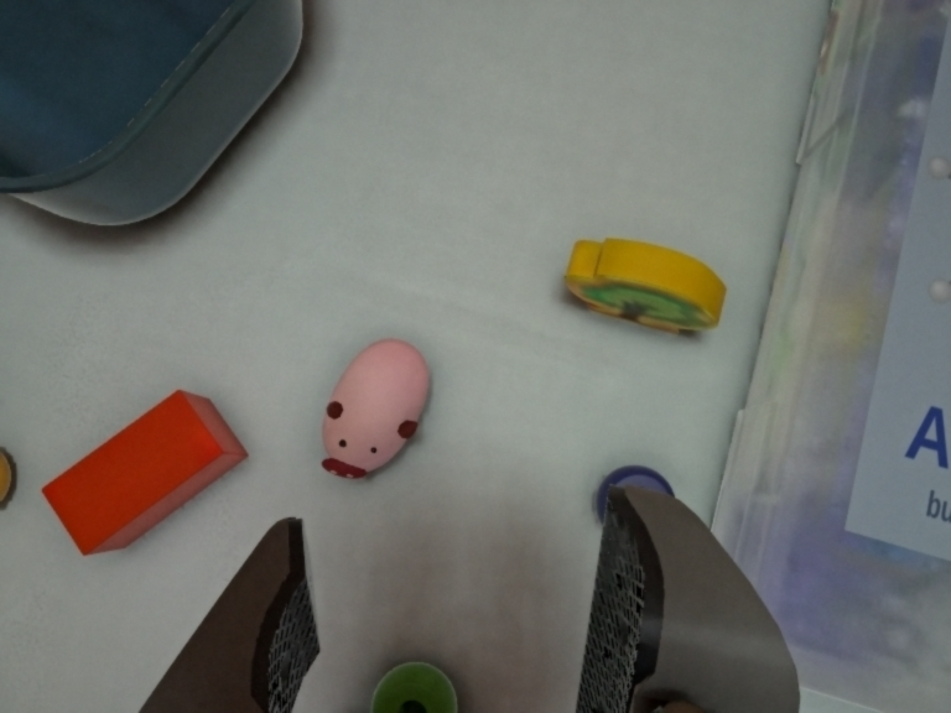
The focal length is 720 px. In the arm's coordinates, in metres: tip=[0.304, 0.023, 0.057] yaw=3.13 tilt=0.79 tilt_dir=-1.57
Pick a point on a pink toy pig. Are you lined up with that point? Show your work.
Pink toy pig: pixel (360, 430)
Where the gripper would land if lowered straight down: (468, 501)
Offset right in the picture ≈ -0.038 m
Offset up in the picture ≈ 0.027 m
Picture right, in the arm's axes = (cos(yaw), sin(yaw)) = (cos(3.13), sin(3.13)) = (-1.000, 0.012)
Picture up, in the arm's axes = (-sin(yaw), cos(yaw)) = (-0.012, -1.000)
Move = offset right * picture right + offset up * picture up = -0.038 * (-1.000, 0.012) + 0.027 * (-0.012, -1.000) = (0.038, -0.027) m
Goal = tip + move = (0.304, 0.023) + (0.038, -0.027) = (0.342, -0.004) m
Distance to move = sqrt(0.038^2 + (-0.027)^2) = 0.047 m
Lined up (within 0.02 m)? 0.047 >= 0.02, so no
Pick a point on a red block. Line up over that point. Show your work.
Red block: pixel (172, 458)
Where the gripper would land if lowered straight down: (468, 501)
Offset right in the picture ≈ -0.106 m
Offset up in the picture ≈ 0.016 m
Picture right, in the arm's axes = (cos(yaw), sin(yaw)) = (cos(3.13), sin(3.13)) = (-1.000, 0.012)
Picture up, in the arm's axes = (-sin(yaw), cos(yaw)) = (-0.012, -1.000)
Move = offset right * picture right + offset up * picture up = -0.106 * (-1.000, 0.012) + 0.016 * (-0.012, -1.000) = (0.106, -0.017) m
Goal = tip + move = (0.304, 0.023) + (0.106, -0.017) = (0.410, 0.006) m
Distance to move = sqrt(0.106^2 + (-0.017)^2) = 0.107 m
Lined up before moving (within 0.02 m)? 0.107 >= 0.02, so no
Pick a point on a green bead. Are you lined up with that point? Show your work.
Green bead: pixel (417, 682)
Where the gripper would land if lowered straight down: (468, 501)
Offset right in the picture ≈ -0.018 m
Offset up in the picture ≈ -0.062 m
Picture right, in the arm's axes = (cos(yaw), sin(yaw)) = (cos(3.13), sin(3.13)) = (-1.000, 0.012)
Picture up, in the arm's axes = (-sin(yaw), cos(yaw)) = (-0.012, -1.000)
Move = offset right * picture right + offset up * picture up = -0.018 * (-1.000, 0.012) + (-0.062) * (-0.012, -1.000) = (0.019, 0.062) m
Goal = tip + move = (0.304, 0.023) + (0.019, 0.062) = (0.323, 0.085) m
Distance to move = sqrt(0.019^2 + 0.062^2) = 0.065 m
Lined up (within 0.02 m)? 0.065 >= 0.02, so no
